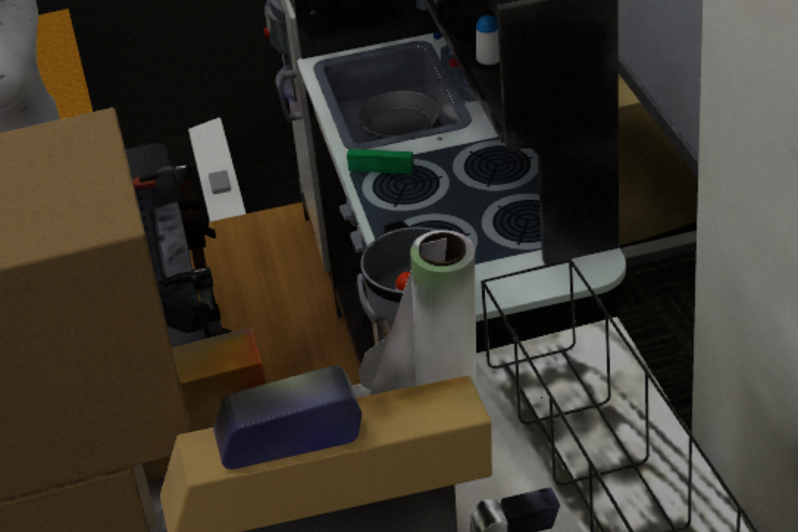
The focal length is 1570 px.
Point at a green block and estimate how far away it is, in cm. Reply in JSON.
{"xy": [376, 162], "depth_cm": 214.6}
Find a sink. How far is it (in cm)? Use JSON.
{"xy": [419, 69], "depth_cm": 243.7}
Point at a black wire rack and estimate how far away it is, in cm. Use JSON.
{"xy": [591, 466], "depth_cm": 124.4}
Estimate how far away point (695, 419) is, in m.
1.769
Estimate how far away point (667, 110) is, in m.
2.430
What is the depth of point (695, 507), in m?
1.341
